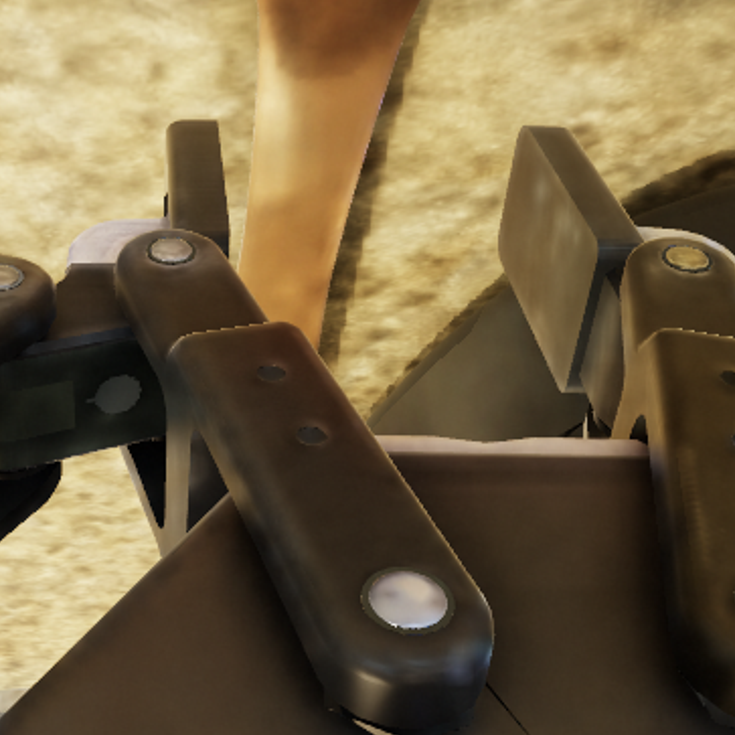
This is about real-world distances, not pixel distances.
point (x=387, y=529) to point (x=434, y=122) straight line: 14.3 cm
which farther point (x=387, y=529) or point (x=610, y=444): Point (x=610, y=444)
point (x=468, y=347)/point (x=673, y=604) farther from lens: Point (x=468, y=347)
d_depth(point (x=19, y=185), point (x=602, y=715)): 13.1 cm
